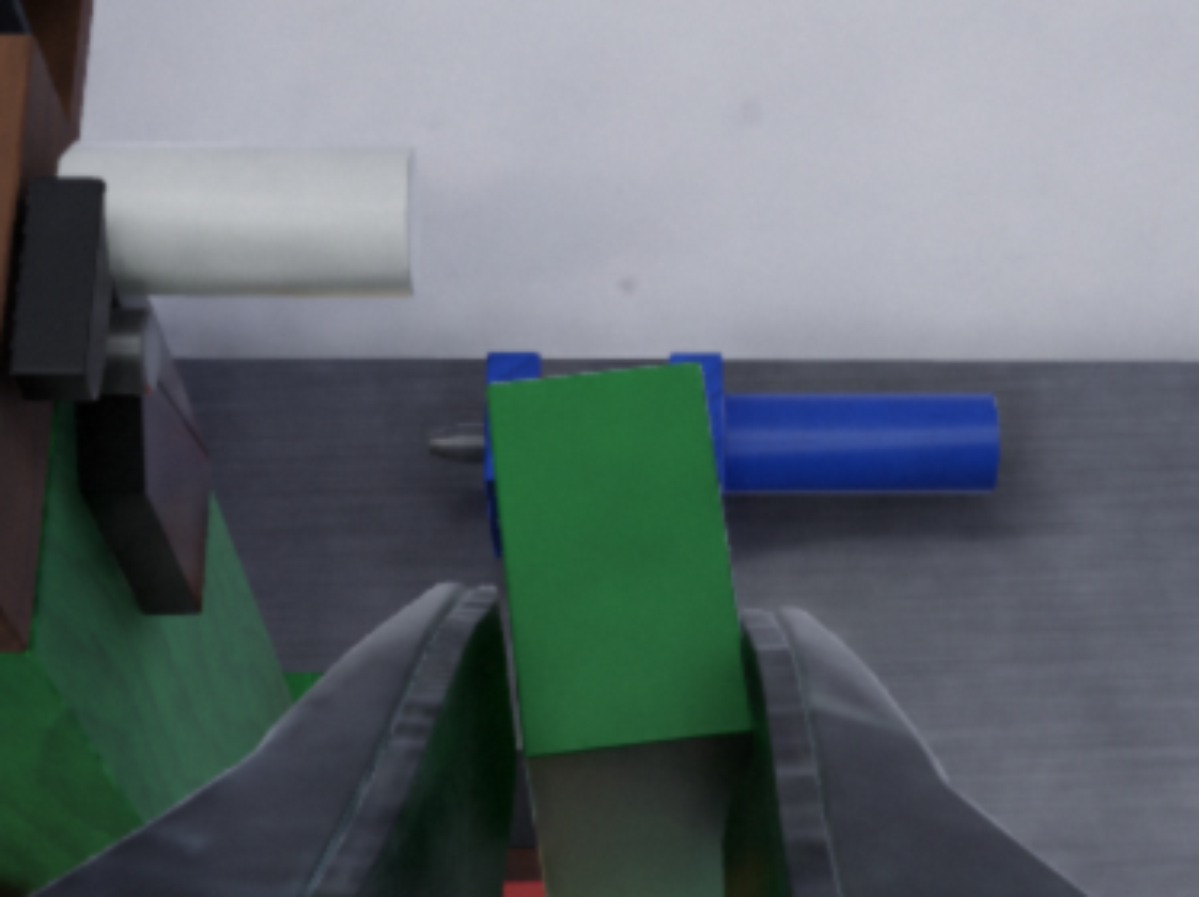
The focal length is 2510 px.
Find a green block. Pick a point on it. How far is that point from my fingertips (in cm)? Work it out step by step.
Where the fingertips would meet: at (632, 589), depth ≈ 14.1 cm
Green block: at (620, 805), depth ≈ 13.7 cm
Ahead = object depth - fingertip depth = 13.7 - 14.1 = -0.4 cm
Right of the fingertips ≈ 0.0 cm
Down from the fingertips ≈ 1.2 cm
Distance = √(ahead² + right² + down²) = √((-0.4)² + 0.0² + 1.2²) = 1.3 cm
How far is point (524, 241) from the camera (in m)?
0.413
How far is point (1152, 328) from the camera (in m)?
0.411
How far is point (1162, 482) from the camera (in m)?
0.391
